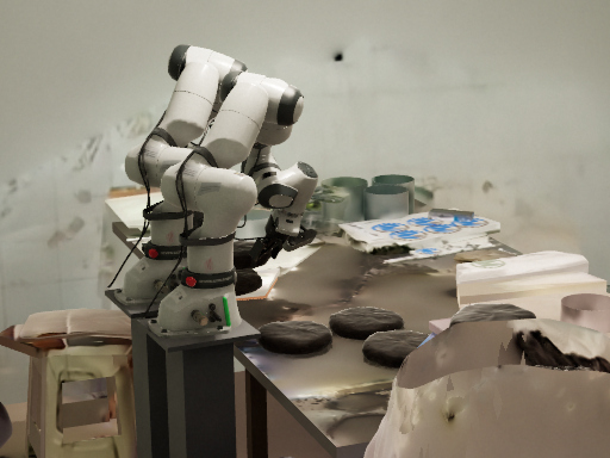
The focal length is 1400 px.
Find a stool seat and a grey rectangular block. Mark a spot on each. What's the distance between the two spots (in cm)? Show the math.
Stool seat: at (43, 335), depth ≈ 434.7 cm
Grey rectangular block: at (448, 215), depth ≈ 493.3 cm
Offset in the image plane ≈ 136.7 cm
Depth offset = 493.3 − 434.7 = 58.6 cm
Total distance = √(offset in the image plane² + depth offset²) = √(136.7² + 58.6²) = 148.7 cm
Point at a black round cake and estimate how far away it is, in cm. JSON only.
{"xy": [315, 336], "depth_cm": 373.7}
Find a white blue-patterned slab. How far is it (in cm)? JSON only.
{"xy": [406, 236], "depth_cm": 474.7}
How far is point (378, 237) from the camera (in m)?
4.742
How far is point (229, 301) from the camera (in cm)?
338.2
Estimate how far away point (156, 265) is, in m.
3.606
